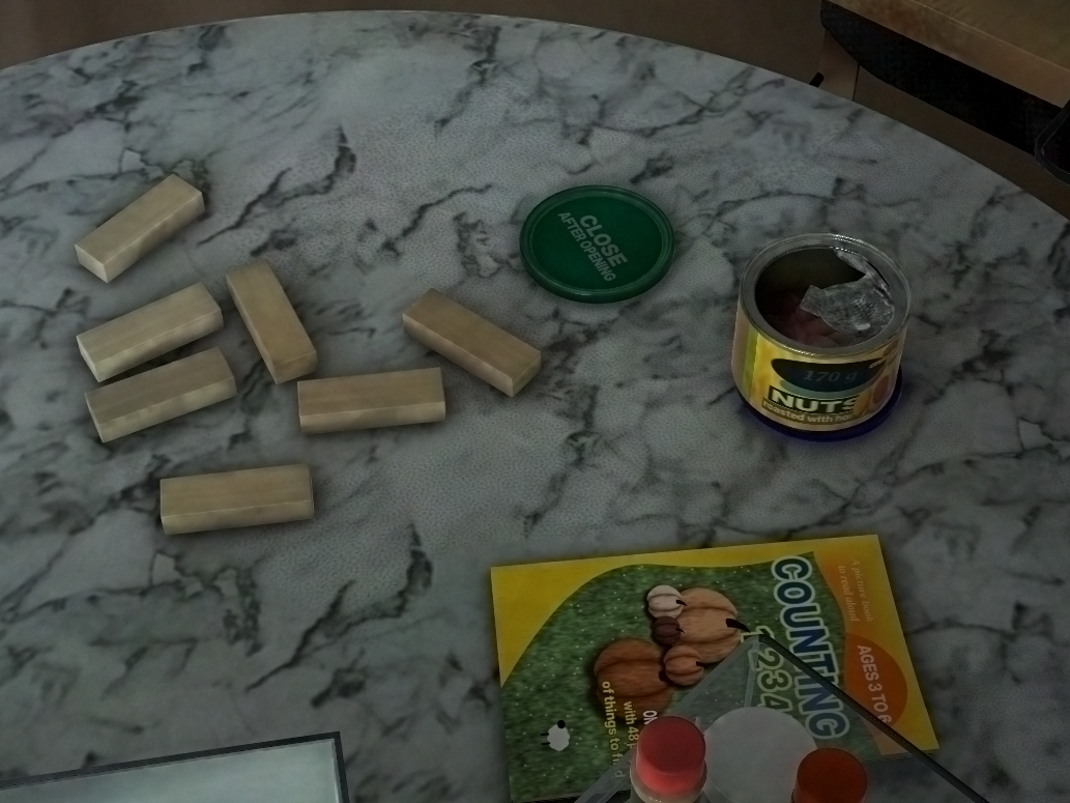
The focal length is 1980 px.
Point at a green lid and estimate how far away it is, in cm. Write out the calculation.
Position in the image: (583, 231)
Edges: (518, 244), (675, 244)
Size in pixels = 675 − 518 = 157 px
Physical size ≈ 8.7 cm
Distance = focal length × physical size ÷ size in pixels = 1980 × 8.7 ÷ 157 = 109.7 cm
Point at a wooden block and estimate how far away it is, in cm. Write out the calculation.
Position in the image: (379, 400)
Edges: (298, 408), (444, 393)
Size in pixels = √((444 − 298)² + (408 − 393)²) = 147 px
Physical size ≈ 7.6 cm
Distance = focal length × physical size ÷ size in pixels = 1980 × 7.6 ÷ 147 = 102.4 cm
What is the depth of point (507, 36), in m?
1.233
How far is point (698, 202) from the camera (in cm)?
113.0
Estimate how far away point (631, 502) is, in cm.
99.6
